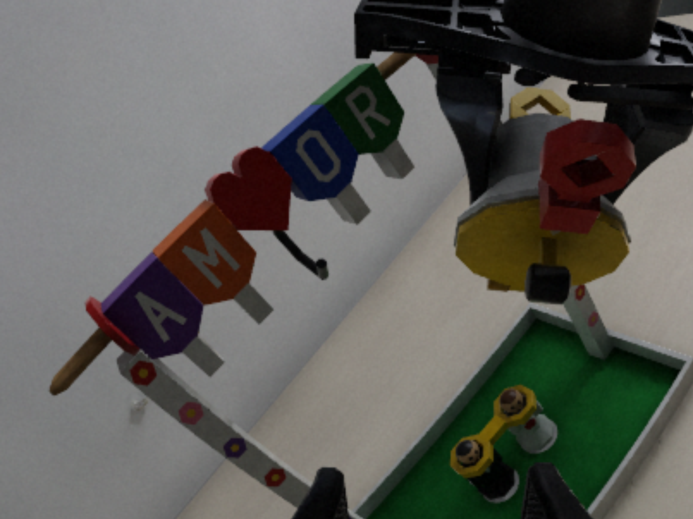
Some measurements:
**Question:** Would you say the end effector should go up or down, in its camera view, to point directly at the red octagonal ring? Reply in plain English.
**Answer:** For the jaws to point directly at the red octagonal ring, the camera frame direction is up.

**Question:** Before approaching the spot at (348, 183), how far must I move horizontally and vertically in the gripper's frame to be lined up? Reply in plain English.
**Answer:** To center the spot at (348, 183) on the tool axis, the gripper moves 3.6 centimeters left and 4.0 centimeters up.

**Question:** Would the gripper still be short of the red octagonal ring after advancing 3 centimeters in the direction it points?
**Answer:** yes

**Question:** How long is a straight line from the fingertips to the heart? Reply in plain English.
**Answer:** Straight-line range from the fingertips to the heart: 15.6 centimeters.

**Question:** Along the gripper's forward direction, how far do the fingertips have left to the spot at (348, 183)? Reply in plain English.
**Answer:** In the gripper's forward direction, the gap from the tips to the spot at (348, 183) measures 15.4 centimeters.

